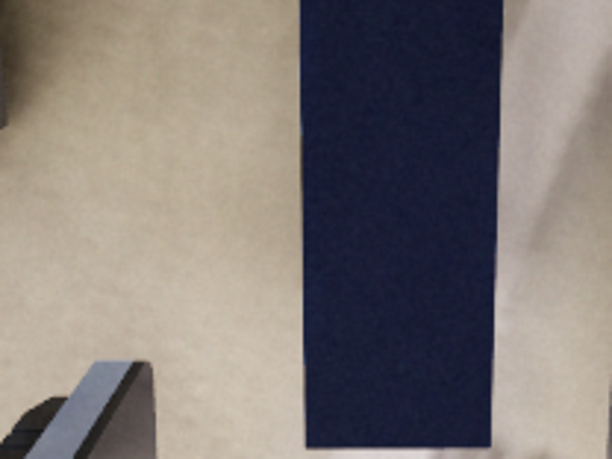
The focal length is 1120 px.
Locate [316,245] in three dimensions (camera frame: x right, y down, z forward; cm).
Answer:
(0.2, 0.3, 19.8)

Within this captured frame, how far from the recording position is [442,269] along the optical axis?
197 millimetres

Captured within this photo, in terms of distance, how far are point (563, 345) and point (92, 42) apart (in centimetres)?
13.7

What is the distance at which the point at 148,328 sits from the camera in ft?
0.94

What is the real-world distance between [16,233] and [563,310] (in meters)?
0.14

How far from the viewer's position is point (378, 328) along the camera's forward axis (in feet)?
0.66

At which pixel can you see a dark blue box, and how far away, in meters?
(386,381), 0.203 meters

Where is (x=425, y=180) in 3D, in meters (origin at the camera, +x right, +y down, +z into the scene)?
(0.021, -0.008, 0.193)

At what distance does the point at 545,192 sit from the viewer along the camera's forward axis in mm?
271

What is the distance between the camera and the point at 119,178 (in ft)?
0.91

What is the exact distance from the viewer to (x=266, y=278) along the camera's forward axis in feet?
0.92

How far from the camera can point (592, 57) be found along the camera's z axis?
0.26 m

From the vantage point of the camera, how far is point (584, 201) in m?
0.27
